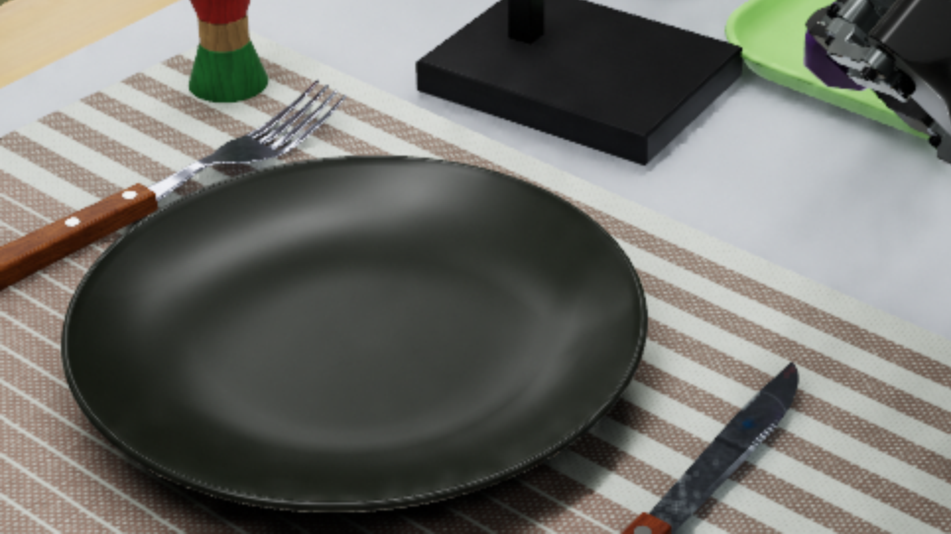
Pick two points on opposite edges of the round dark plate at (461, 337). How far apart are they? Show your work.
True size ≈ 20.9 cm
Edges: (61, 333), (647, 333)
Size in the image = 647 − 61 = 586 px
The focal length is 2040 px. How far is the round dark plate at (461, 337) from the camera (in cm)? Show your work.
Distance from the camera = focal length × true size / size in the image = 2040 × 20.9 / 586 = 72.8 cm
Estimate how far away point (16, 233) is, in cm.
81.6
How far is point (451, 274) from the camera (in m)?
0.788
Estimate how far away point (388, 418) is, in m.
0.715
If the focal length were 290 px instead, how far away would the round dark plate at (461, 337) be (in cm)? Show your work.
Distance from the camera = focal length × true size / size in the image = 290 × 20.9 / 586 = 10.3 cm
